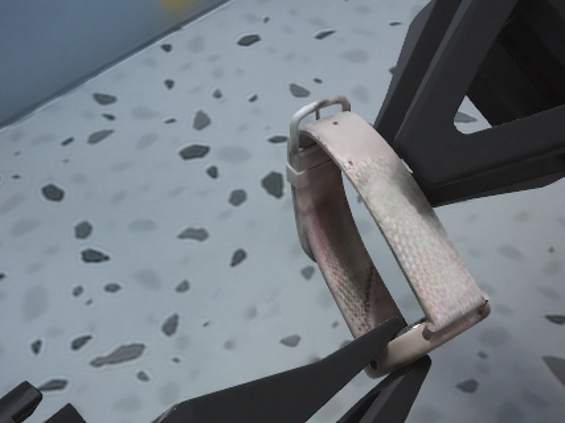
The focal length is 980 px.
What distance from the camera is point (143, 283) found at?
572 millimetres

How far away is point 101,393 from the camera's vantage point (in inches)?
20.35

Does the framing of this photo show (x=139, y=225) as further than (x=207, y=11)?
No

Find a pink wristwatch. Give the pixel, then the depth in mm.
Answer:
[409, 212], 245 mm

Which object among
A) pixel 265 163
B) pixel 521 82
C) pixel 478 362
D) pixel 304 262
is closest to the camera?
pixel 521 82

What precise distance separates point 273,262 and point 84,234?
4.84 inches

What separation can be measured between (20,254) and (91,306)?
0.068 m

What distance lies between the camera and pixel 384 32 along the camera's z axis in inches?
29.20

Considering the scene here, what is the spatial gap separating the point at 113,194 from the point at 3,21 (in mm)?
144

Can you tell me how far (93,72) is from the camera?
2.387 ft

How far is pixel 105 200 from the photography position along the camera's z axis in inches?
24.75

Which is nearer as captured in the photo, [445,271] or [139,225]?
[445,271]

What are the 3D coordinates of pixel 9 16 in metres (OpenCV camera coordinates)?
(-0.185, -0.132, 0.661)

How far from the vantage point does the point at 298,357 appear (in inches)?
20.60

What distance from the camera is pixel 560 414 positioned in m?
0.484

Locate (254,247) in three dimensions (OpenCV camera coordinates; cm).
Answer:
(-1.7, 2.2, 58.6)

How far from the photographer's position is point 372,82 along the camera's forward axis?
697mm

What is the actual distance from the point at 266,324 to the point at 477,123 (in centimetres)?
21.6
